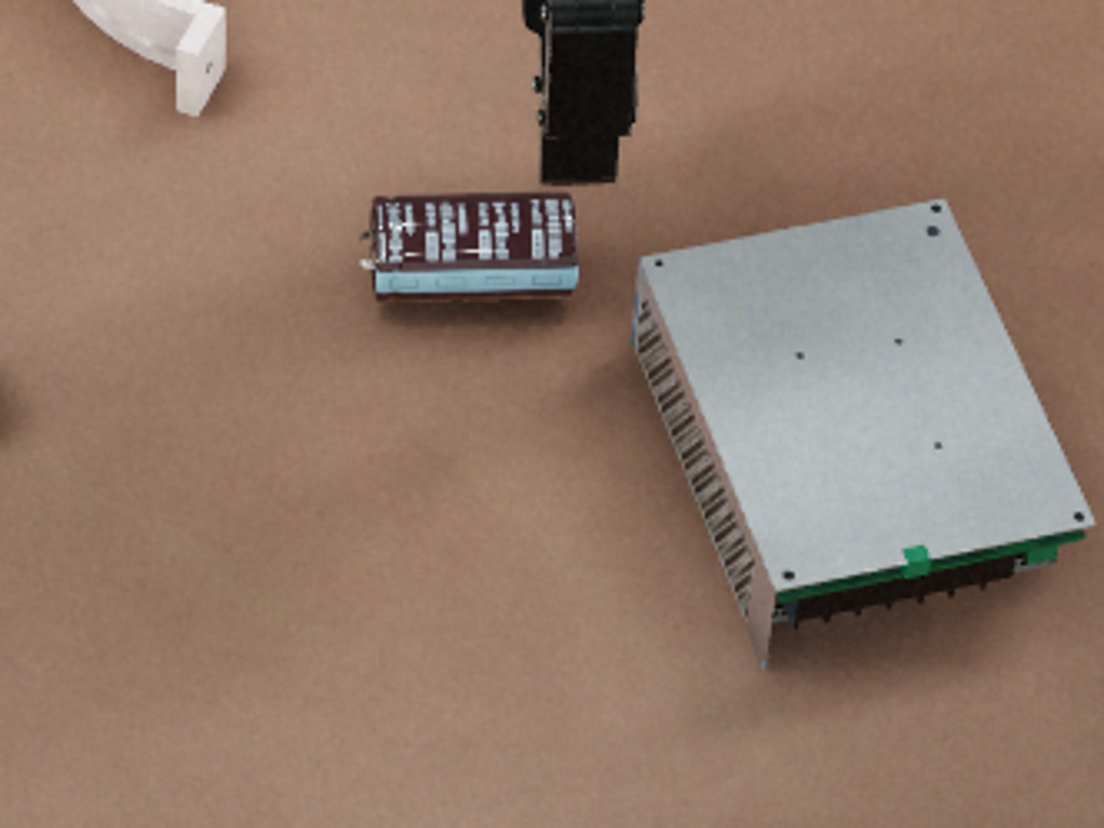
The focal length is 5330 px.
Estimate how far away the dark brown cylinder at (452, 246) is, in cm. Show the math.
Real size ≈ 6.3 cm
Edge pixels: (369, 249), (577, 244)
Size in the image = sqrt((577 - 369)^2 + (249 - 244)^2) = 208 px
Depth = focal length * real size / size in the image = 5330 * 6.3 / 208 = 161.4 cm
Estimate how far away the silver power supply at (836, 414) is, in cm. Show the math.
Real size ≈ 10.2 cm
Edge pixels: (685, 474), (1010, 345)
Size in the image = sqrt((1010 - 685)^2 + (474 - 345)^2) = 350 px
Depth = focal length * real size / size in the image = 5330 * 10.2 / 350 = 155.3 cm
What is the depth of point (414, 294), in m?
1.611
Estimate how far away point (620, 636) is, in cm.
154.4
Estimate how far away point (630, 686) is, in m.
1.532
